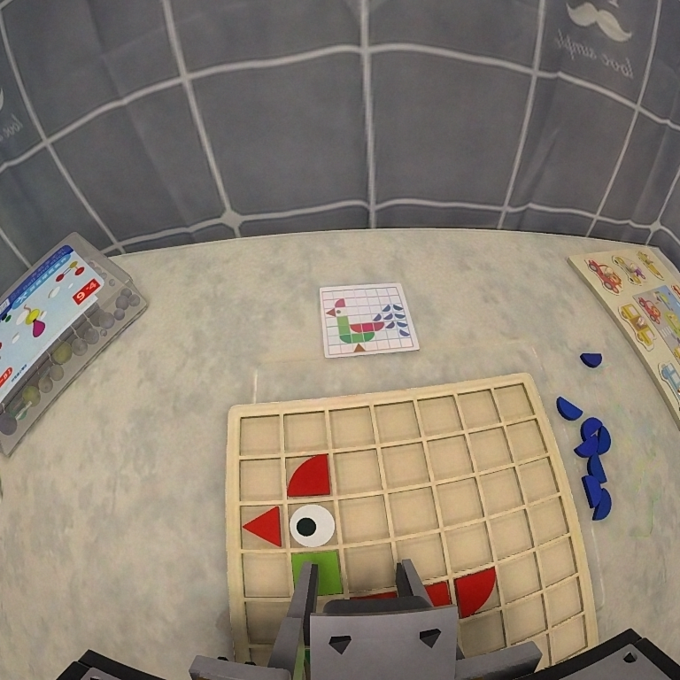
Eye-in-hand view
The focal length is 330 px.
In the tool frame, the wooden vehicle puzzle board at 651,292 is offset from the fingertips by 37.5 cm to the right, 17.9 cm up and 13.7 cm forward.
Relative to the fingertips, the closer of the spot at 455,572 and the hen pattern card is the spot at 455,572.
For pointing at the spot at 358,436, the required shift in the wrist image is up.
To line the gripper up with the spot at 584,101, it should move 24.3 cm to the right and 36.1 cm up.
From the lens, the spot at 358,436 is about 20.3 cm away.
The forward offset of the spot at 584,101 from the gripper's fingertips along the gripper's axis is 5.6 cm.
